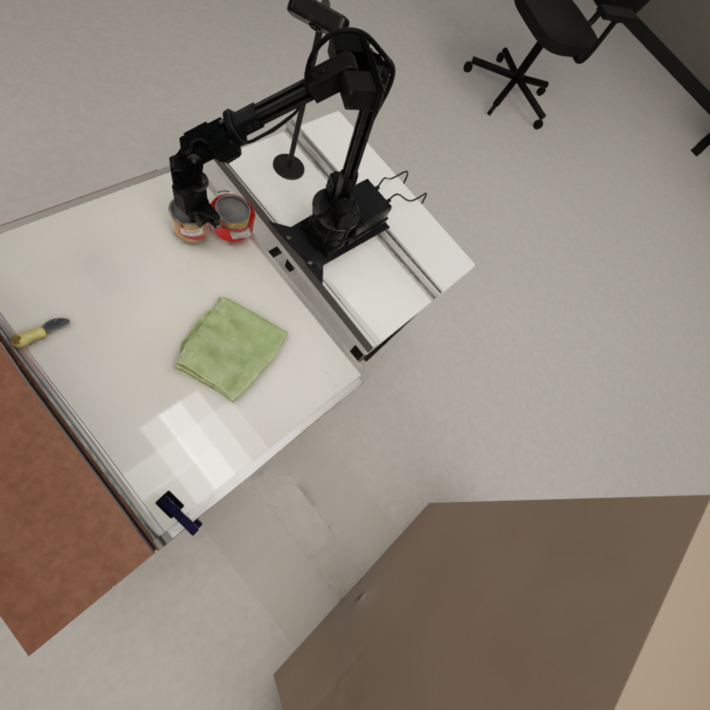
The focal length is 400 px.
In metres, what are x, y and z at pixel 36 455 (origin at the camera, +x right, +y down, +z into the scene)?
(-0.415, 0.131, 0.527)

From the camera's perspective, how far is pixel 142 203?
798mm

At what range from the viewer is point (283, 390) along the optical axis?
76.0 centimetres

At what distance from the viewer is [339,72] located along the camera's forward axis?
1.710 ft

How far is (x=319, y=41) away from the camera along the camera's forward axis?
19.28 inches

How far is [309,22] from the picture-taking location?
0.59 meters

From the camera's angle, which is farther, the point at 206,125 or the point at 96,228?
the point at 96,228

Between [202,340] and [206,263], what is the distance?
6.75 inches

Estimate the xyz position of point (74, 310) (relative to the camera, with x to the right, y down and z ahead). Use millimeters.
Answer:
(-480, -76, 692)

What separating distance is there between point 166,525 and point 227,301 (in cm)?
39.3

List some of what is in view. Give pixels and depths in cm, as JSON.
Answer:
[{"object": "grey topped can", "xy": [184, 235], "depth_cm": 77.1}, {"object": "green rag", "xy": [225, 360], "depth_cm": 72.7}]

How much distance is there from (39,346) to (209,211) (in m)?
0.35

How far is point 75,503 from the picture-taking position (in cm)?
52.3

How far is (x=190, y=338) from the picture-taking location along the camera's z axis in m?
0.72

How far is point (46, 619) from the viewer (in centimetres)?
47.7

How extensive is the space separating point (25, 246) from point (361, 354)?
2.385ft

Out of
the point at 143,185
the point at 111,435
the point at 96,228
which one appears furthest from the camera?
the point at 143,185

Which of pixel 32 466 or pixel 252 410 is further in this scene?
pixel 252 410
